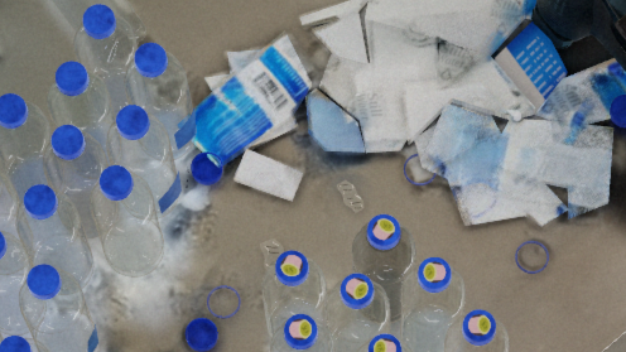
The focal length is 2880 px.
Q: Length of the label scraps @ 495,187 (meters)? Number only.
A: 0.18
Q: What is the depth value of the plastic bottle @ 76,345 (meters)? Number only.
A: 2.54
Q: What is the depth value of the blue label @ 542,66 (meters)? Number only.
A: 2.68
Q: Could you estimate how far the label scraps @ 495,187 is from the camera (meters)? Number only.
A: 2.65
Q: Can you tell whether the blue label @ 542,66 is broader than 0.12 m? Return a boolean.
A: false
Q: The white label scraps @ 400,111 is how far from the blue printed label @ 258,107 (meters)? Number only.
A: 0.13
Q: How broad is the label scraps @ 495,187 (meters)? Number only.
A: 0.10
